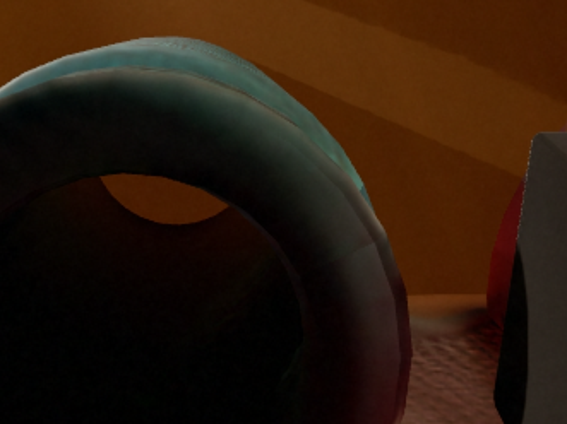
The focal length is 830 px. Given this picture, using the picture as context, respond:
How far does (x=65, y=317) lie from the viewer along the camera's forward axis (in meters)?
0.097

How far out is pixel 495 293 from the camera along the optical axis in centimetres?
17.0

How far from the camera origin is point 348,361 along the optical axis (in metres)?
0.053

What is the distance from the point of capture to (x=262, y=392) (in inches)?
3.10

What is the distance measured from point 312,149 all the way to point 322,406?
1.6cm

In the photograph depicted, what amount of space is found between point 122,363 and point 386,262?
0.050m

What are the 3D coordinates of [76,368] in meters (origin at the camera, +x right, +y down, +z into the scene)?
(-0.022, 0.016, 0.087)

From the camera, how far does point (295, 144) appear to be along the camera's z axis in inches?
1.96

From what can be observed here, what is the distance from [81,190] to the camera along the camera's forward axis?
0.145 meters

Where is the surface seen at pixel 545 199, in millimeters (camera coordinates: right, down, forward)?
(19, -1, 63)

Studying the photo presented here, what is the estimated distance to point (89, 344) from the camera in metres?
0.095

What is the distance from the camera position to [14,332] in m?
0.081

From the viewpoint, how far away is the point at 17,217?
95mm

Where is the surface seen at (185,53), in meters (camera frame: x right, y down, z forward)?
(-0.007, -0.012, 0.062)
